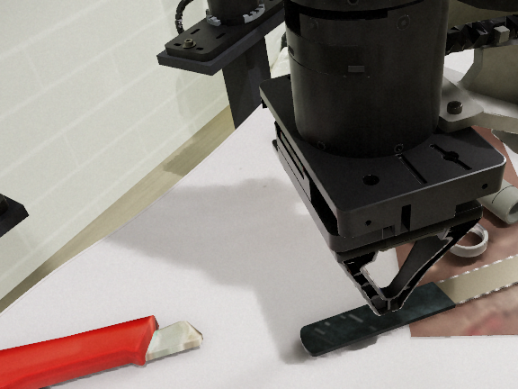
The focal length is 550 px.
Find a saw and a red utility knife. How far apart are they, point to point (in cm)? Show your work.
Saw: pixel (336, 330), depth ≈ 31.3 cm
Red utility knife: pixel (113, 346), depth ≈ 31.8 cm
Gap across the image ≈ 12.9 cm
Depth gap = 31.8 − 31.3 = 0.5 cm
Distance = √(gap across the image² + depth gap²) = √(12.9² + 0.5²) = 12.9 cm
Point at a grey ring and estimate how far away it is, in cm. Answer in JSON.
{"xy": [456, 248], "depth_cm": 34.2}
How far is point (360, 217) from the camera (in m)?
0.185
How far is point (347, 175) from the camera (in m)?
0.197
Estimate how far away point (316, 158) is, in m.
0.207
